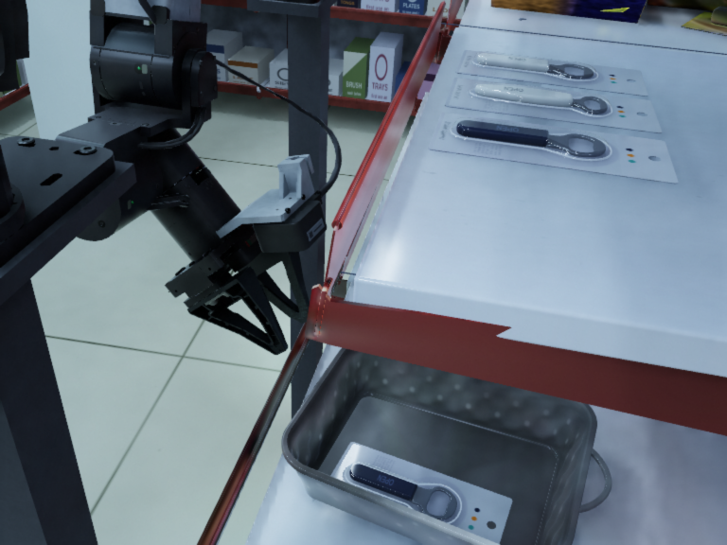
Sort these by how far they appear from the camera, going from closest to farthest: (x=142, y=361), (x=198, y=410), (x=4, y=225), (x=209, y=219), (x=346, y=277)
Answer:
(x=4, y=225) < (x=209, y=219) < (x=198, y=410) < (x=142, y=361) < (x=346, y=277)

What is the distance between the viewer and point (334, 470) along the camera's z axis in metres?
0.667

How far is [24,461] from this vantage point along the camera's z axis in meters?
0.390

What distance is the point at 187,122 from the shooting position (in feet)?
1.724

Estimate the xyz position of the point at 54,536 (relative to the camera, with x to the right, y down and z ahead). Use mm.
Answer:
(-189, 161, 434)

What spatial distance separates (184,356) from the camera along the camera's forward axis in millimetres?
1911

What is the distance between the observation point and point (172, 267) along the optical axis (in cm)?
226.2

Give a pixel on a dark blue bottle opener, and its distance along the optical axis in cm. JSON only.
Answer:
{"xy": [605, 149], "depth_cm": 47.9}

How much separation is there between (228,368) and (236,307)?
10.56 inches

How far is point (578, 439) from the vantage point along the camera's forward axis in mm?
665

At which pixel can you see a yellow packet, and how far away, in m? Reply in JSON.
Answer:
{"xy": [706, 20], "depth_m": 0.820}

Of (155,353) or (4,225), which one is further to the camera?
(155,353)

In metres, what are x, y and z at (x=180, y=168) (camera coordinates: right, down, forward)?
(-0.141, -0.080, 0.546)

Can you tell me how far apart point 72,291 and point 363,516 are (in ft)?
5.734

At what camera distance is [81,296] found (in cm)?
210.9

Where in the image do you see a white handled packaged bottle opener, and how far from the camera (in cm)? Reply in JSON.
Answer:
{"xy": [607, 116], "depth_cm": 54.5}

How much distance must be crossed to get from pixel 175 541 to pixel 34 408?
1.166 metres

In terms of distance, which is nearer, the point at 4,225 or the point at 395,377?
the point at 4,225

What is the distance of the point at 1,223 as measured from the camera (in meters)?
0.319

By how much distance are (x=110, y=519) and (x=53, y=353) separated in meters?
0.596
